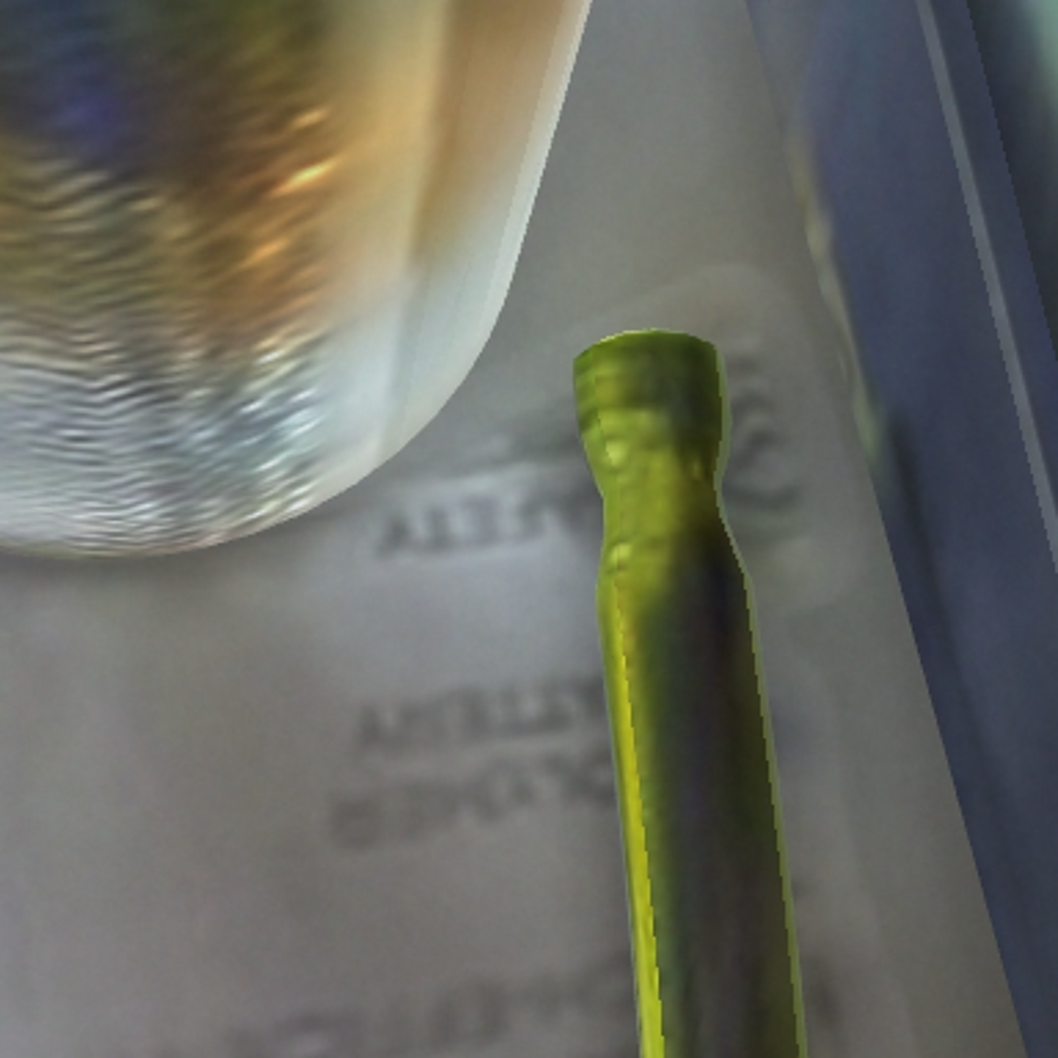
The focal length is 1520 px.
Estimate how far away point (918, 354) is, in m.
0.113
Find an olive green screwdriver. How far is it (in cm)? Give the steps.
Pixel: (706, 905)
Edge pixels: (606, 705), (765, 689)
Apparent size = sqrt((765 - 606)**2 + (705 - 689)**2) = 160 px
Physical size ~ 1.2 cm
Depth = focal length * physical size / apparent size = 1520 * 1.2 / 160 = 11.4 cm
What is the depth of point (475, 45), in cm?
8.1
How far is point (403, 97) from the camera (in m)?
0.080
